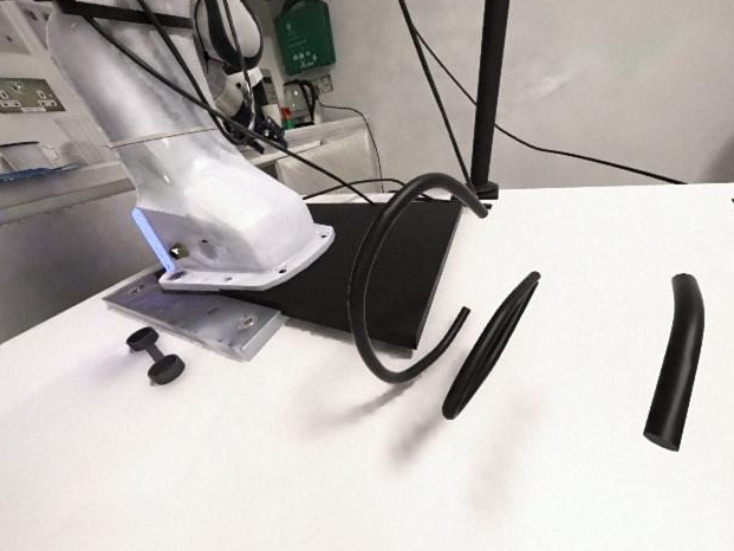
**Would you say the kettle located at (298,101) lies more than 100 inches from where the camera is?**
Nope.

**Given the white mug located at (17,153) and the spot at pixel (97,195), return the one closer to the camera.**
The spot at pixel (97,195).

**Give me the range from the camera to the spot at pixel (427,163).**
62.1 inches.

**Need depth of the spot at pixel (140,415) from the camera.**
6.7 inches.

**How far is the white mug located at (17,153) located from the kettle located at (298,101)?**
46.2 inches.

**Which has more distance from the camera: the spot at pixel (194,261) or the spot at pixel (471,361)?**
The spot at pixel (194,261).

